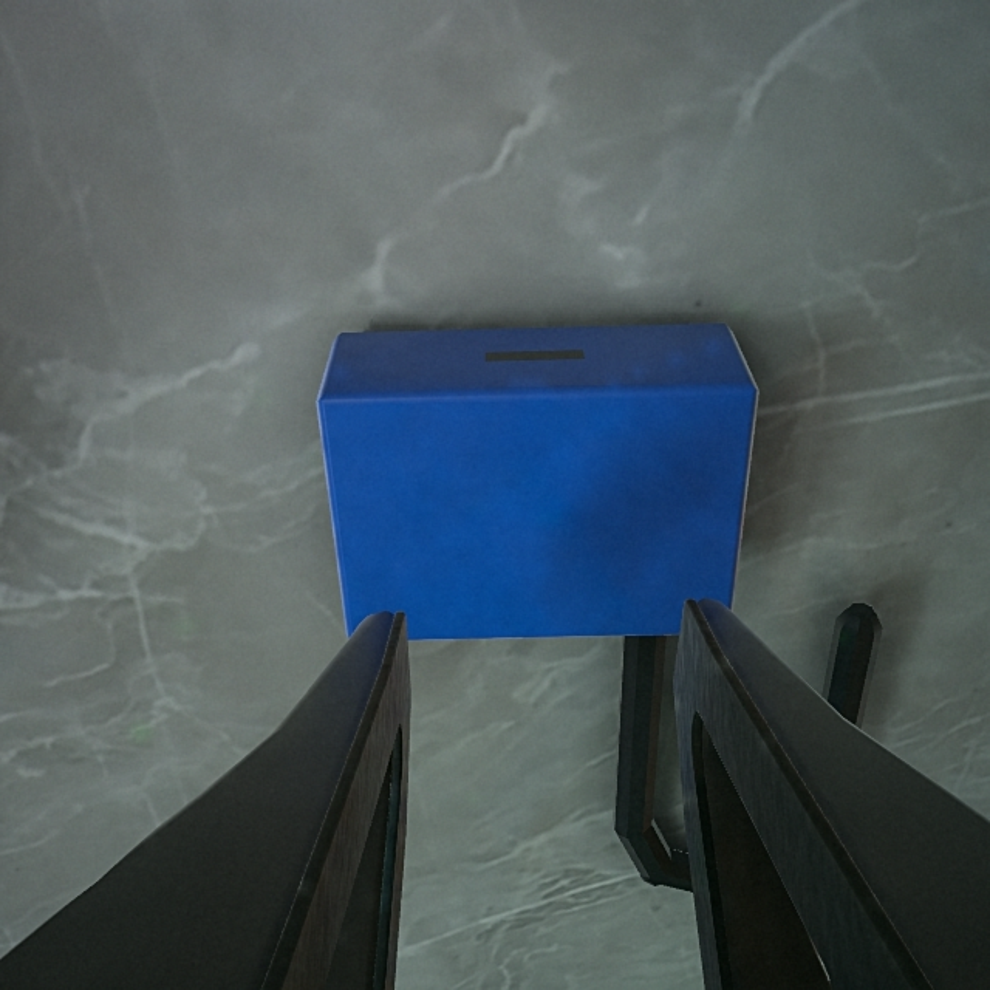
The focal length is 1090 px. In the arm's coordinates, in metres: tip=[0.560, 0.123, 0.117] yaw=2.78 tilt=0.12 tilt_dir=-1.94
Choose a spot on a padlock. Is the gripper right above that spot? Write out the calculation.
Padlock: pixel (505, 505)
Going straight down, the gripper lands at: (534, 525)
Offset right in the picture: about -0.005 m
Offset up in the picture: about 0.004 m
Picture right, in the arm's axes = (cos(yaw), sin(yaw)) = (cos(2.78), sin(2.78)) = (-0.935, 0.354)
Picture up, in the arm's axes = (-sin(yaw), cos(yaw)) = (-0.354, -0.935)
Move = offset right * picture right + offset up * picture up = -0.005 * (-0.935, 0.354) + 0.004 * (-0.354, -0.935) = (0.003, -0.006) m
New position = tip + move = (0.560, 0.123) + (0.003, -0.006) = (0.563, 0.117) m
Length of the move = sqrt(0.003^2 + (-0.006)^2) = 0.007 m
Lined up (within 0.02 m)? 0.007 < 0.02, so yes
